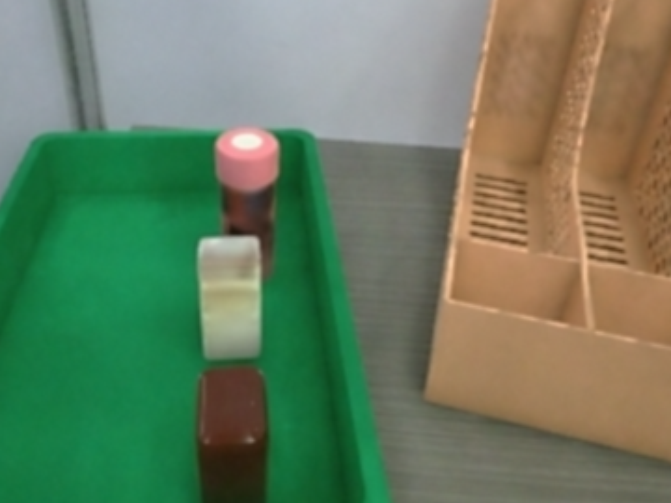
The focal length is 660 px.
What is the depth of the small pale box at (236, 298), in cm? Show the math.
True size ≈ 3.9 cm
Edges: (199, 298), (260, 298)
Apparent size = 260 − 199 = 61 px
Distance = focal length × true size / apparent size = 660 × 3.9 / 61 = 42.2 cm
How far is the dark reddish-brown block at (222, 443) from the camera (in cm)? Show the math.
True size ≈ 3.7 cm
Edges: (194, 443), (269, 443)
Apparent size = 269 − 194 = 75 px
Distance = focal length × true size / apparent size = 660 × 3.7 / 75 = 32.6 cm
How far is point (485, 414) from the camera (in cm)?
41.7
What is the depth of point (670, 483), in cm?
38.3
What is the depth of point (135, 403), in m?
0.42
